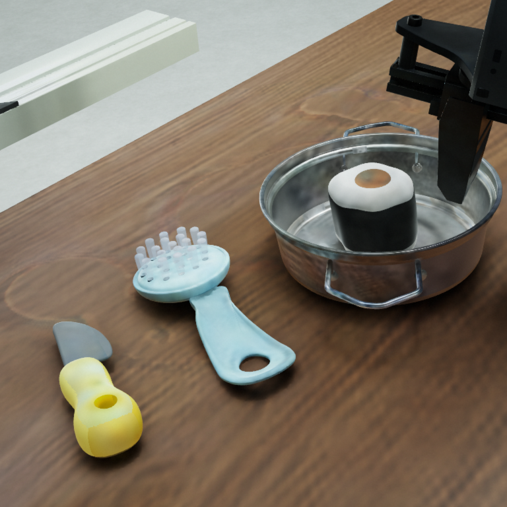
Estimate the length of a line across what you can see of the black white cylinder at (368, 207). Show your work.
Physical size ≈ 3.6 cm
Edge pixels: (331, 212), (415, 203)
Size in the image = √((415 − 331)² + (212 − 203)²) = 84 px
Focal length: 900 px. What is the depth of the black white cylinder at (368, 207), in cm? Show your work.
Distance from the camera = focal length × physical size ÷ size in the image = 900 × 3.6 ÷ 84 = 38.6 cm
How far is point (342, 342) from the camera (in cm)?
35.1
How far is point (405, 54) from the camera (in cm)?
33.9
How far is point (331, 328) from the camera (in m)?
0.36
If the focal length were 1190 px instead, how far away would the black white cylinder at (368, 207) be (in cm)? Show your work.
Distance from the camera = focal length × physical size ÷ size in the image = 1190 × 3.6 ÷ 84 = 51.0 cm
